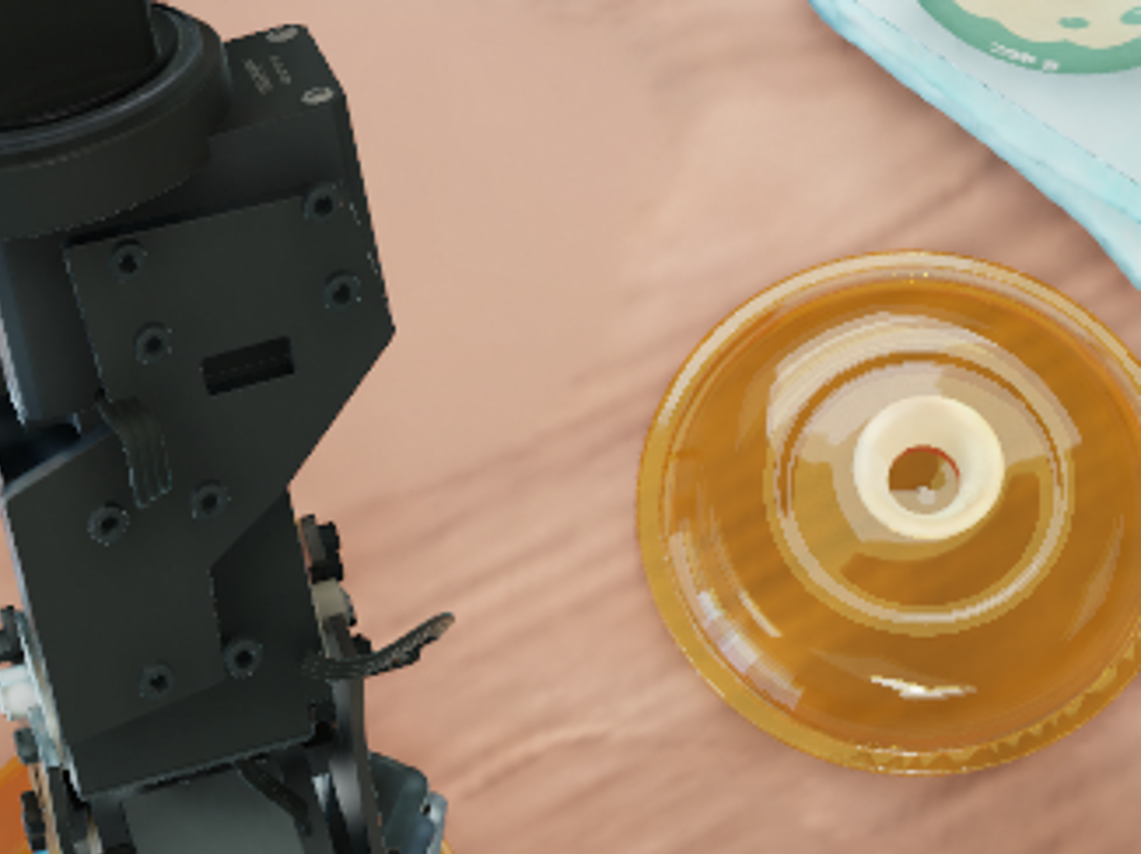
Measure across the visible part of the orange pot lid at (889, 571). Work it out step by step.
Actual size: about 8.7 cm
Edge pixels: (889, 249), (889, 773)
Size in pixels = 773 - 249 = 524 px
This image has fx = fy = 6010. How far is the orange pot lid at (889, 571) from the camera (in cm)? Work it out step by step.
Depth = focal length * actual size / size in pixels = 6010 * 8.7 / 524 = 99.8 cm
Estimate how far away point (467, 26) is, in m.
0.99
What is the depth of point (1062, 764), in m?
0.95
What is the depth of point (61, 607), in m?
0.74
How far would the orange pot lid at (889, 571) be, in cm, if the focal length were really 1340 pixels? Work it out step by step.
Depth = focal length * actual size / size in pixels = 1340 * 8.7 / 524 = 22.2 cm
